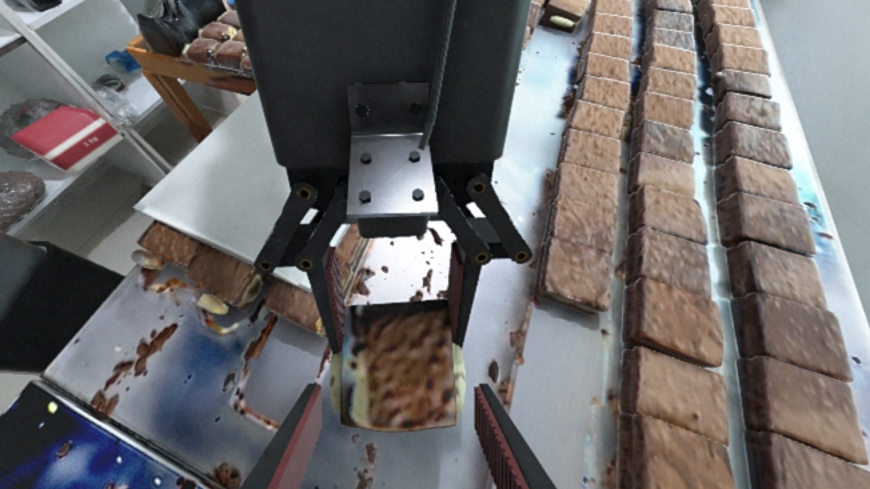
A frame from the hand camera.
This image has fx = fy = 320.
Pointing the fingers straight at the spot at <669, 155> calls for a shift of 315 mm right and 168 mm up.
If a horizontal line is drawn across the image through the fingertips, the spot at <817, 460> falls below it.
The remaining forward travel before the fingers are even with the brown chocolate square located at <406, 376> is 9 mm.
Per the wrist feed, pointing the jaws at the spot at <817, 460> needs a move down.
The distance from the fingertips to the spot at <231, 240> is 211 mm.
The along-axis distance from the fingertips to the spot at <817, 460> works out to 48 mm.
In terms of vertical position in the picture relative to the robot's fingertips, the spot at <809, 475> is further down.
